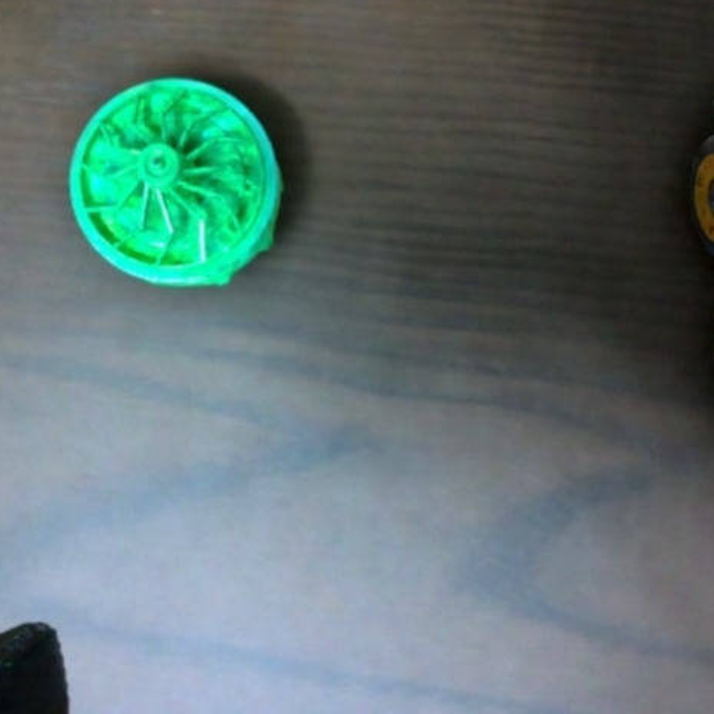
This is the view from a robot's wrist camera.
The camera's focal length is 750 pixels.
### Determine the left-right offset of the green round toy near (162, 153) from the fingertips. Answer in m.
0.058 meters left.

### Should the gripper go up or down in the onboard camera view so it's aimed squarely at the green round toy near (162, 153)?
Head up to aim at the green round toy near (162, 153).

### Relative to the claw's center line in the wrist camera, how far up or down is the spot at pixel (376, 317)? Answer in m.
It's 0.003 meters up.

